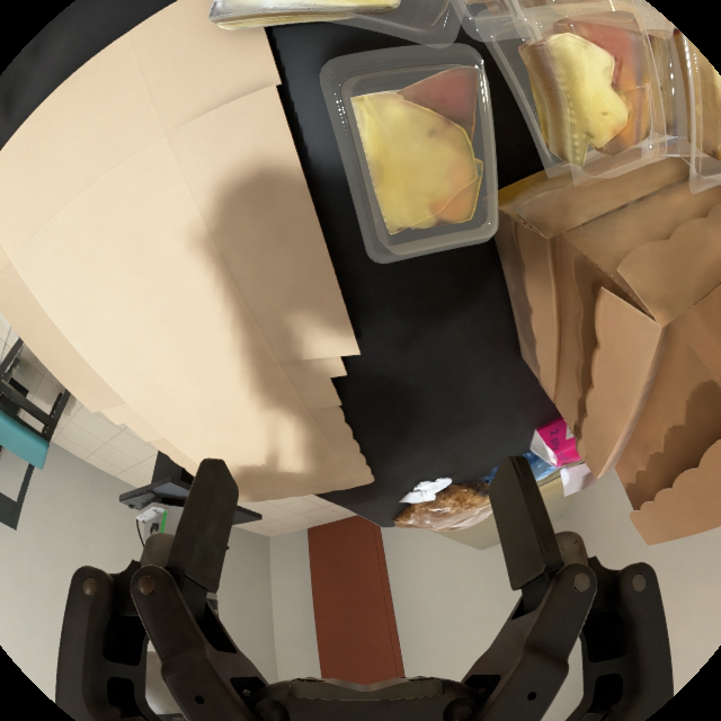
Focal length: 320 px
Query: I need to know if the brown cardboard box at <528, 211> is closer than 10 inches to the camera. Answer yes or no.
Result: Yes
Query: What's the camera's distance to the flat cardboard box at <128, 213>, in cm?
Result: I'd estimate 16.8 centimeters.
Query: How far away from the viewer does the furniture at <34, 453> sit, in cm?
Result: Around 89.9 centimeters.
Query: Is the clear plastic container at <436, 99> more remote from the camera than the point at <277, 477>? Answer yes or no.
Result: No
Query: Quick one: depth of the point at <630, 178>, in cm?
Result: Close to 12.6 centimeters.
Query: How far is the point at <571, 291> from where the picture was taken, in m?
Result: Depth: 0.158 meters.
